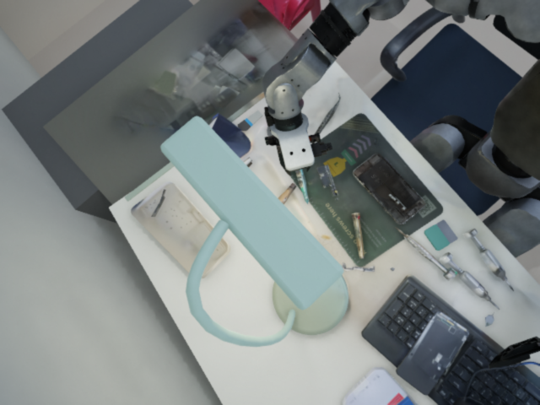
| dist the phone screen assembly at (436, 342) to the long silver screwdriver at (420, 249) | 0.162 m |
| real distance the green mat at (382, 234) to the surface at (268, 210) | 0.400 m |
| sensor-to-green mat at (382, 234) distance | 0.646 m |
| estimated 3D distance, the surface at (305, 239) to the surface at (537, 238) | 0.602 m |
| the black keyboard at (413, 297) camera distance | 0.604 m |
| estimated depth of the long silver screwdriver at (420, 249) | 0.621 m |
| Euclidean distance the translucent parts box at (185, 235) to the black keyboard at (413, 297) | 0.442 m |
| the surface at (493, 378) → the surface at (424, 113) length | 0.713 m |
